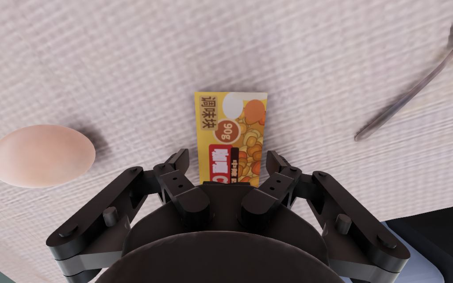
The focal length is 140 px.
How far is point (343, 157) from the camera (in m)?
0.168
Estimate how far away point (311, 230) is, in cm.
5.8
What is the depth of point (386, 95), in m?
0.145
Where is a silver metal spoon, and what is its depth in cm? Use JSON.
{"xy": [365, 134], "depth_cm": 15.4}
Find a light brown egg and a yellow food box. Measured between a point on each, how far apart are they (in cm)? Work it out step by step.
Light brown egg: at (38, 146), depth: about 11.6 cm
Yellow food box: at (238, 134), depth: about 14.1 cm
Offset across the image: about 17.1 cm
Depth offset = 14.1 - 11.6 = 2.5 cm
Straight-line distance = sqrt(offset across the image^2 + depth offset^2) = sqrt(17.1^2 + 2.5^2) = 17.3 cm
